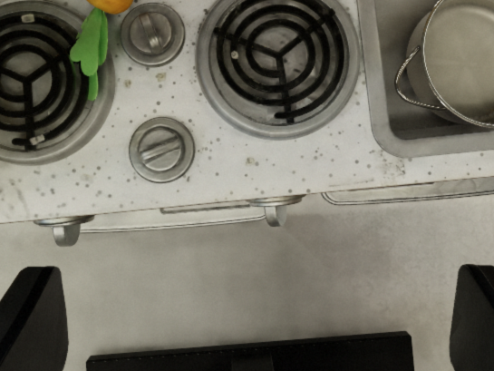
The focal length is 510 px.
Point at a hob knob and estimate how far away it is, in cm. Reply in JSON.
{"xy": [152, 34], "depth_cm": 39.8}
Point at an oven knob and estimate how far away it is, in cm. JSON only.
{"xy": [64, 239], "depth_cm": 44.1}
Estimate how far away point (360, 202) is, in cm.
54.4
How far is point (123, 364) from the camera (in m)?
0.916
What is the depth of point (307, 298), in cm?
96.1
